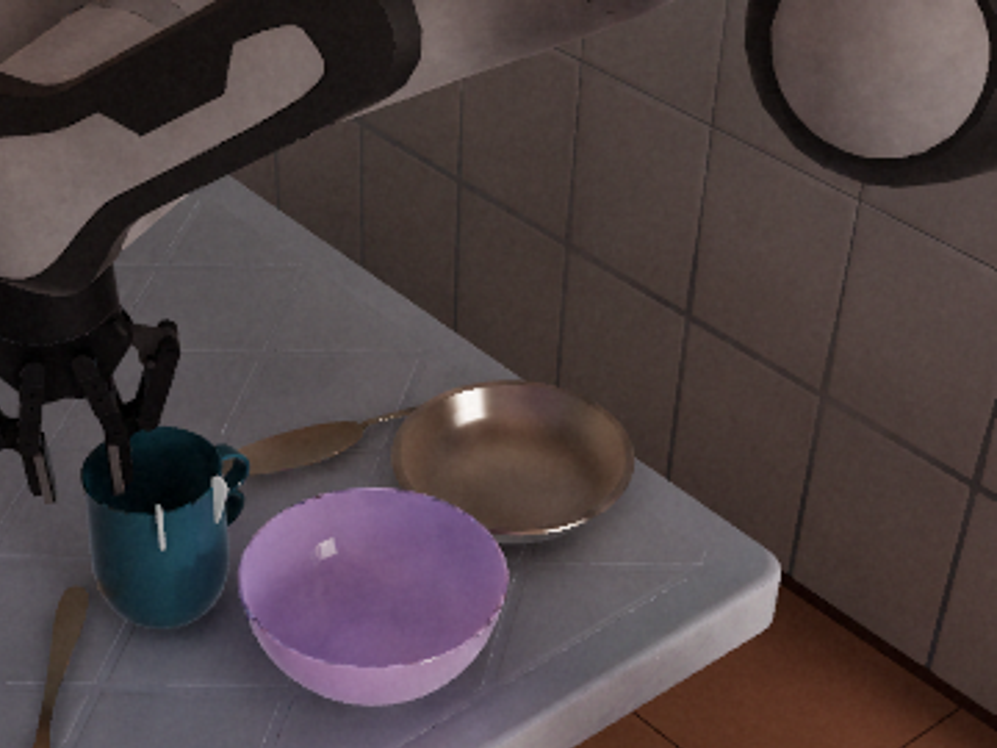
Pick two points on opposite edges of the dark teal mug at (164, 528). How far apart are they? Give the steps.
Real size ≈ 11.9 cm
Edge pixels: (164, 426), (164, 628)
Apparent size = 628 − 426 = 202 px
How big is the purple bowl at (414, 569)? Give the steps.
Real size ≈ 15.1 cm
Edge pixels: (241, 597), (506, 597)
Apparent size = 506 − 241 = 265 px
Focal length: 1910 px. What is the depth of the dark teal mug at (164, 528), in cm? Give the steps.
Distance from the camera = focal length × real size / apparent size = 1910 × 11.9 / 202 = 112.5 cm
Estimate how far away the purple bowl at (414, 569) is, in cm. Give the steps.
Distance from the camera = focal length × real size / apparent size = 1910 × 15.1 / 265 = 108.8 cm
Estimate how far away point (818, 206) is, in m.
2.000
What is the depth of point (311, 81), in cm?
71.8
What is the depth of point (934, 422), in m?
1.996
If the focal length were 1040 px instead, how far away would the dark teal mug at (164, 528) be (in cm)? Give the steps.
Distance from the camera = focal length × real size / apparent size = 1040 × 11.9 / 202 = 61.3 cm
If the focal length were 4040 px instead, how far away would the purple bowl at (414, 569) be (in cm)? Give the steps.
Distance from the camera = focal length × real size / apparent size = 4040 × 15.1 / 265 = 230.2 cm
